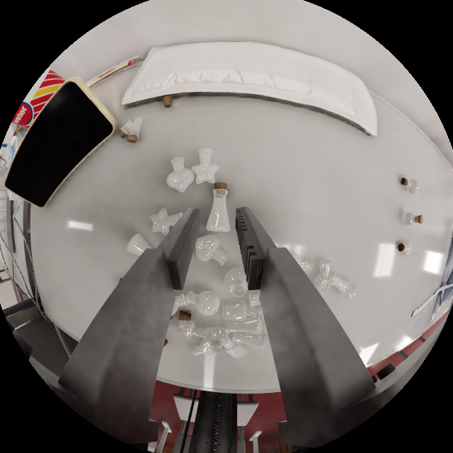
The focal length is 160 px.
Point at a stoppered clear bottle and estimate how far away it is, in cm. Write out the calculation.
Location: (219, 216)
Edges: (218, 189), (218, 231)
Apparent size = 231 - 189 = 42 px
Real size ≈ 2.8 cm
Distance = focal length · real size / apparent size = 160 · 2.8 / 42 = 10.7 cm
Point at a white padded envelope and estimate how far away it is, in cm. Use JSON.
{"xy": [316, 86], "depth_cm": 9.2}
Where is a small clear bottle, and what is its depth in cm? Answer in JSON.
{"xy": [209, 169], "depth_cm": 10.6}
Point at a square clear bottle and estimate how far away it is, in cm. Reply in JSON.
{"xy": [235, 313], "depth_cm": 11.2}
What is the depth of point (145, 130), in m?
0.117
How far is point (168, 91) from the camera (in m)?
0.103
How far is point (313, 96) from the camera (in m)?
0.098
